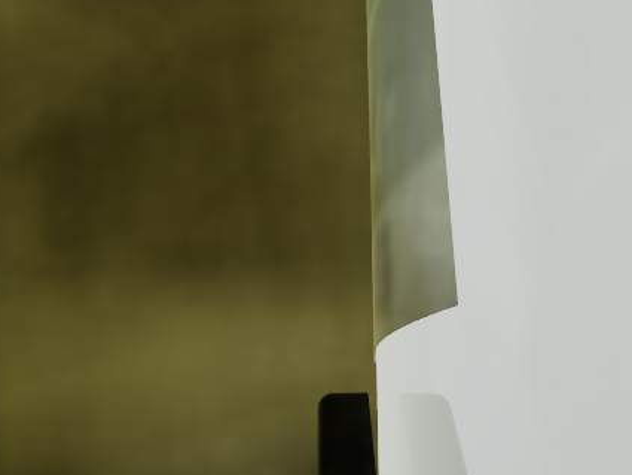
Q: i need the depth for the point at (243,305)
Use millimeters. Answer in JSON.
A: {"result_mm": 172}
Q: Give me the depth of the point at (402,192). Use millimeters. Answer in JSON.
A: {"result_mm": 65}
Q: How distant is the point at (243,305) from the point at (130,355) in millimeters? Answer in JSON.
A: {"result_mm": 35}
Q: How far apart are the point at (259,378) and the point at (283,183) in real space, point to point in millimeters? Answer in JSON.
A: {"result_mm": 57}
